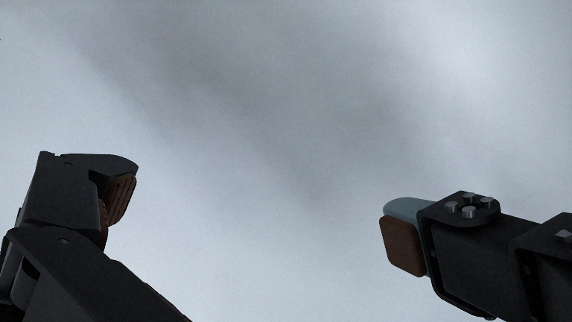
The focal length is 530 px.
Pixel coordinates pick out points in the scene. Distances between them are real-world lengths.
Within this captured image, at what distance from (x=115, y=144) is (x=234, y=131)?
3.17 inches

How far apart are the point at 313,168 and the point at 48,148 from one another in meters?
0.18

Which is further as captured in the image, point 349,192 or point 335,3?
point 349,192

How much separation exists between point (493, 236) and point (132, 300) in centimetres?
9.4

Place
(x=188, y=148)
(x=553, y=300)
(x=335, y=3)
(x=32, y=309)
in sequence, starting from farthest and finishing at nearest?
(x=188, y=148)
(x=335, y=3)
(x=553, y=300)
(x=32, y=309)

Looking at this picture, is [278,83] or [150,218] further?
[150,218]

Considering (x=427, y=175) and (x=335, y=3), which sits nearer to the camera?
(x=335, y=3)

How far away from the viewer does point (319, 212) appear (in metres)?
0.36

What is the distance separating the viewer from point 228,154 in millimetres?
348

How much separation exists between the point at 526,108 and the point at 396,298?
16.0 centimetres

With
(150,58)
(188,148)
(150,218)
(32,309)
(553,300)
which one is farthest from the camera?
(150,218)

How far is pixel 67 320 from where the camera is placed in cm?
9.3

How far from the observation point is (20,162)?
36.2cm

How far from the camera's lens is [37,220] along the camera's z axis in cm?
11.1

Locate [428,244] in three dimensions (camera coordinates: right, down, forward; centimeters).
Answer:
(4.5, 2.6, 16.6)

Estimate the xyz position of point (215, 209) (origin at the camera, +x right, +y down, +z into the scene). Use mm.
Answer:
(-49, 33, 365)

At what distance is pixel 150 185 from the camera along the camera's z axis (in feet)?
1.19

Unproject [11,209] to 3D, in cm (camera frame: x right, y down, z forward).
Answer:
(-19.6, 3.4, 37.7)

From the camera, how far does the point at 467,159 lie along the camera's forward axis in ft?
1.10

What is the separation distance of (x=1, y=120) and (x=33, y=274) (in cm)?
28.6

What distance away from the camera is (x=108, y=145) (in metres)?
0.35

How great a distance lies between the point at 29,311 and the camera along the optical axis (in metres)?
0.10

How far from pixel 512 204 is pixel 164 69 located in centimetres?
24.1
